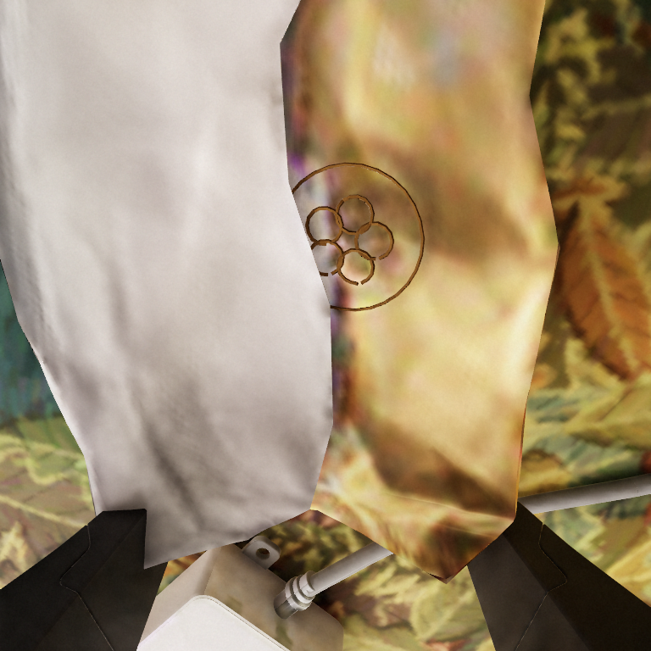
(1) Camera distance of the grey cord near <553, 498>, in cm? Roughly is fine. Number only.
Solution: 17
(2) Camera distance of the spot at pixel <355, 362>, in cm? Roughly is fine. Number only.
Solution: 10
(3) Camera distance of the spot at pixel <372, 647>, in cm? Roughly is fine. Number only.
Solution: 21
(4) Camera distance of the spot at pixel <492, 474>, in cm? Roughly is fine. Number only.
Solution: 9
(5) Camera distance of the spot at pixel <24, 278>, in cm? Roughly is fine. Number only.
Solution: 9
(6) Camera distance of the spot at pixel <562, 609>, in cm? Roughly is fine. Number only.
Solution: 8
